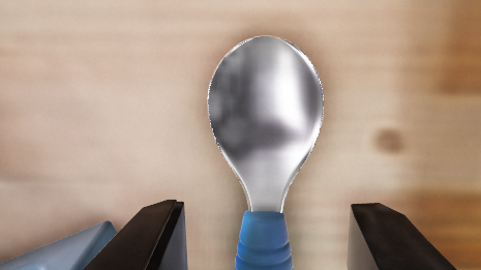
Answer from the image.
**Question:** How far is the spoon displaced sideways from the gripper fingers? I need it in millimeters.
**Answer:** left 6

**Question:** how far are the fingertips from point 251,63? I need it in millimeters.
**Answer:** 49

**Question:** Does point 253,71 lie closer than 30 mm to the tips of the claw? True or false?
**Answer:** False.

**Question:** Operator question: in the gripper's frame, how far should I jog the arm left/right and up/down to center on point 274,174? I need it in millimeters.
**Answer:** right 2 and up 15

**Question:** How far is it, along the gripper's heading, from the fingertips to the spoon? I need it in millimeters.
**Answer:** 10

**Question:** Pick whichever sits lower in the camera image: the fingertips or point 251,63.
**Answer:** The fingertips.

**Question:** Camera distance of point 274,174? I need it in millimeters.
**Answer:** 114

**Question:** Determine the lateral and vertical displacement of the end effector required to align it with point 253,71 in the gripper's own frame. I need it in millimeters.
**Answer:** left 4 and up 45

